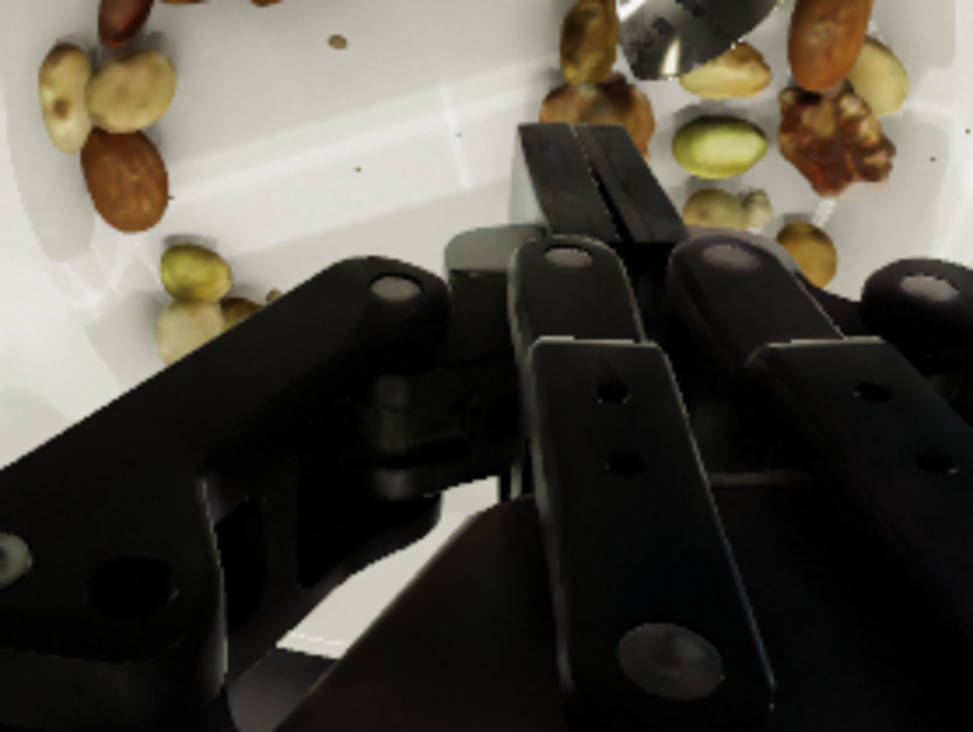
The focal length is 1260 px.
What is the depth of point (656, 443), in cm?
9.2
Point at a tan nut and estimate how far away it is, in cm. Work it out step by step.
Pixel: (110, 89)
Endpoints: (84, 91), (175, 91)
Span in the image = 175 - 84 = 91 px
Physical span ≈ 1.4 cm
Distance from the camera = focal length * physical span / span in the image = 1260 * 1.4 / 91 = 19.4 cm
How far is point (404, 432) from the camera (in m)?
0.123
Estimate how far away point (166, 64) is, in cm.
20.2
